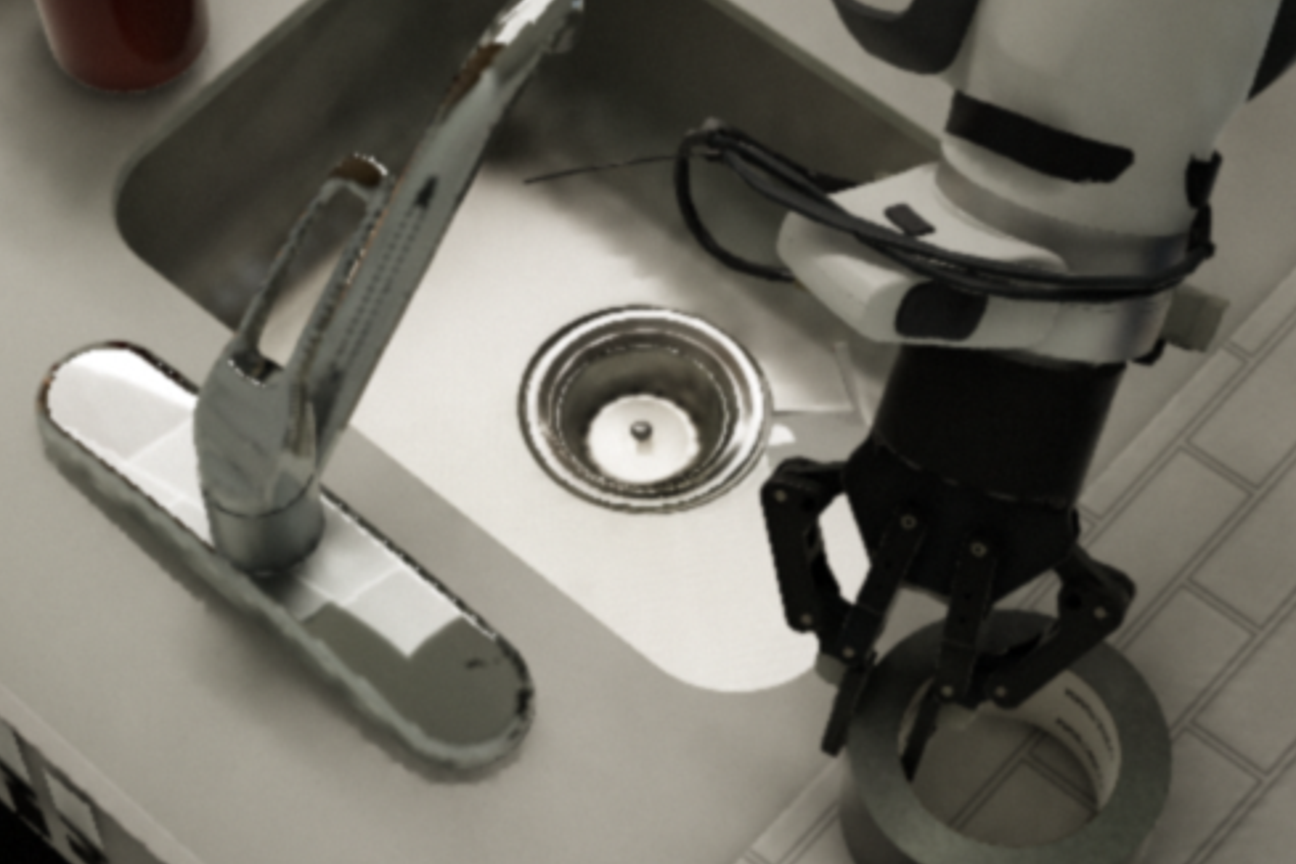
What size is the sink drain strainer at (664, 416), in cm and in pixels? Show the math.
True span ≈ 8.1 cm
Edge pixels: (554, 416), (728, 416)
Span in the image = 728 − 554 = 174 px
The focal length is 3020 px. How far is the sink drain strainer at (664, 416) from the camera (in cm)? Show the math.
Distance = focal length × true span / span in the image = 3020 × 8.1 / 174 = 140.6 cm
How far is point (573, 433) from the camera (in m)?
1.432
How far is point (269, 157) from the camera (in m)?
1.421
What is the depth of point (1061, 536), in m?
1.032
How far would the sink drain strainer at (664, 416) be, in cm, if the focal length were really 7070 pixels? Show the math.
Distance = focal length × true span / span in the image = 7070 × 8.1 / 174 = 329.1 cm
